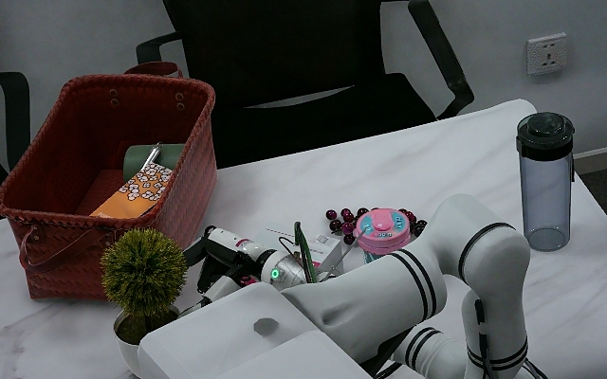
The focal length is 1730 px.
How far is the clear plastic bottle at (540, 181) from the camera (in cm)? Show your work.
True size ≈ 7.3 cm
Edges: (520, 181), (571, 181)
Size in the image = 571 - 520 = 51 px
Depth = focal length · true size / size in the image = 1730 · 7.3 / 51 = 247.6 cm
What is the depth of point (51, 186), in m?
2.674
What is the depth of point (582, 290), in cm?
248.1
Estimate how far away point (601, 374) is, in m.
2.358
